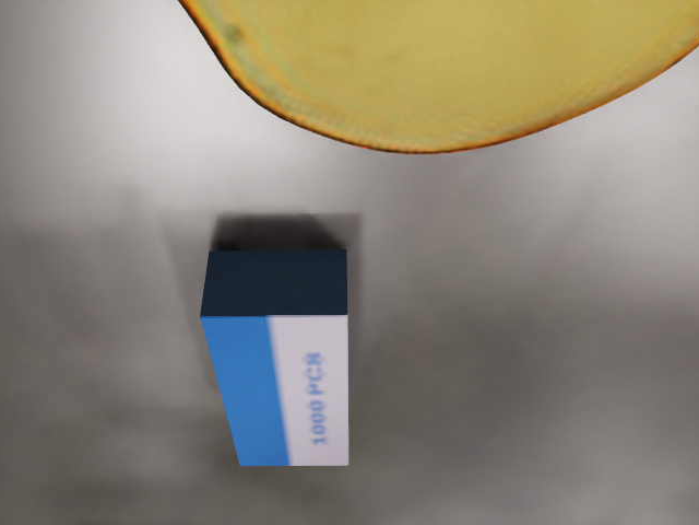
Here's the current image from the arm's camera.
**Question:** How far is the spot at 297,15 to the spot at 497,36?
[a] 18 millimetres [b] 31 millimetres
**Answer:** b

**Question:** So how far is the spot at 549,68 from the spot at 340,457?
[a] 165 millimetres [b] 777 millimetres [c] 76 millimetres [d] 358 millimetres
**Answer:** a

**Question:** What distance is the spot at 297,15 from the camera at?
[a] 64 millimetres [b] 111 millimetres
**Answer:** b

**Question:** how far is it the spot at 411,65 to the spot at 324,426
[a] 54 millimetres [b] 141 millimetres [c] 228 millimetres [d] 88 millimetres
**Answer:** b

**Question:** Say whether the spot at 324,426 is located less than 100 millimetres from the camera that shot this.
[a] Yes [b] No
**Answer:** b

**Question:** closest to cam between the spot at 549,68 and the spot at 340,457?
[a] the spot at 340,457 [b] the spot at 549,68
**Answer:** b

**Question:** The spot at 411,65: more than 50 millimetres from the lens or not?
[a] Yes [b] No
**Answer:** a

